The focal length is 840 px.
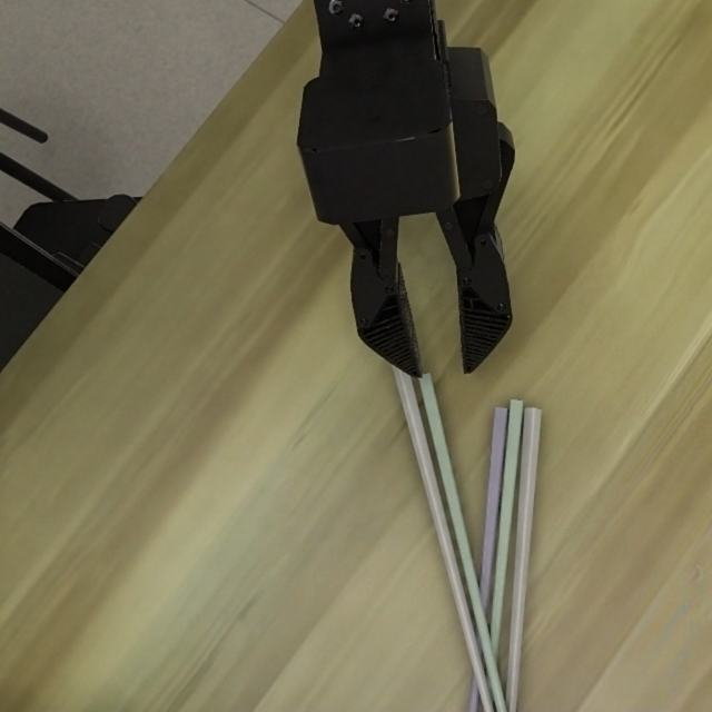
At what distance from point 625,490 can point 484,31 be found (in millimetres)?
312

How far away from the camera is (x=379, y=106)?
0.840 ft

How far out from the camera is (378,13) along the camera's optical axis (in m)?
0.29

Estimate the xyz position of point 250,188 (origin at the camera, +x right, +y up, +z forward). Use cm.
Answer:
(-7.0, 11.2, 56.3)

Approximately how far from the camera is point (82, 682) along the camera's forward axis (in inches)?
19.80

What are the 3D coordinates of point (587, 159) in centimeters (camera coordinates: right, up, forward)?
(14.6, 12.3, 52.9)

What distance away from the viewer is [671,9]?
54.5cm

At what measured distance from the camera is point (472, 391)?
50.7 cm

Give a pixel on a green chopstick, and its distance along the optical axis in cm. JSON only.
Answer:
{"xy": [434, 415], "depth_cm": 49.8}

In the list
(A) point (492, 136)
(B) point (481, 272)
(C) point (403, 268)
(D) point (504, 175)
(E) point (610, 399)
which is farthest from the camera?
(C) point (403, 268)

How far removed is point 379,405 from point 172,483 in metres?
0.14

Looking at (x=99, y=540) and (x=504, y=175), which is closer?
(x=504, y=175)

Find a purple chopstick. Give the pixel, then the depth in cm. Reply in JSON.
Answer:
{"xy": [502, 423], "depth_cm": 49.1}

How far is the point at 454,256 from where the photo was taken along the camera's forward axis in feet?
1.34

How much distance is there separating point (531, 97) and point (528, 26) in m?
0.05

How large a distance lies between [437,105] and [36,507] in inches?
15.82

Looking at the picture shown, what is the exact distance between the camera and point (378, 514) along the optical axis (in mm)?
498

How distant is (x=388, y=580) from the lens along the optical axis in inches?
19.22

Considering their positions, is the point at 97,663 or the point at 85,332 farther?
the point at 85,332
